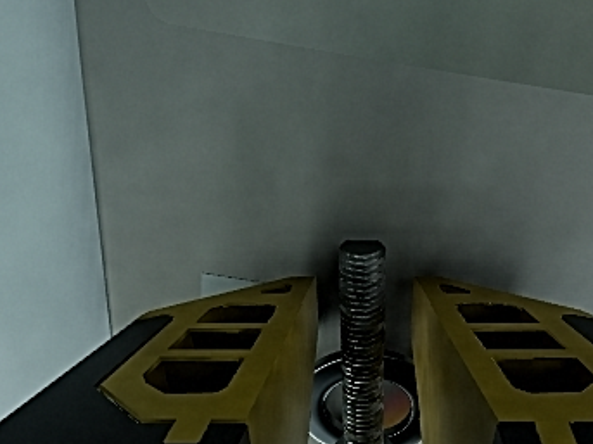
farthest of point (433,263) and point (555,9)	point (433,263)
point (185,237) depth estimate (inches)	4.5
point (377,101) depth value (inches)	3.7
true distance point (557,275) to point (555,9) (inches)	2.0
